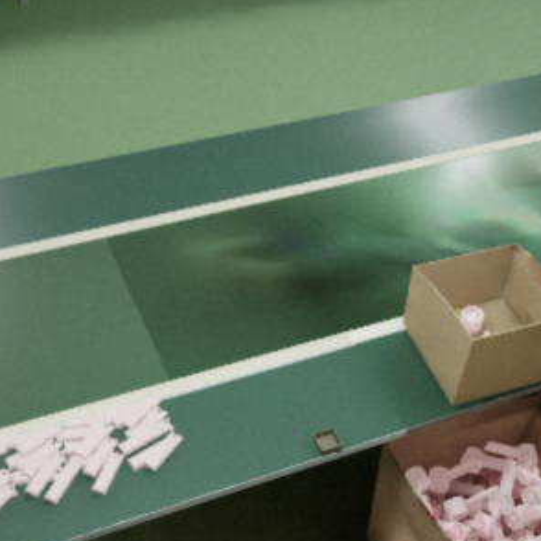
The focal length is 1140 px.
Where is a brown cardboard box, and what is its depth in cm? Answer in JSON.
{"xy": [538, 311], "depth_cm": 305.8}
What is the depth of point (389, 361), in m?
3.02
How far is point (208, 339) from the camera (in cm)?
299.8
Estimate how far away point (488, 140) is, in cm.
379.6
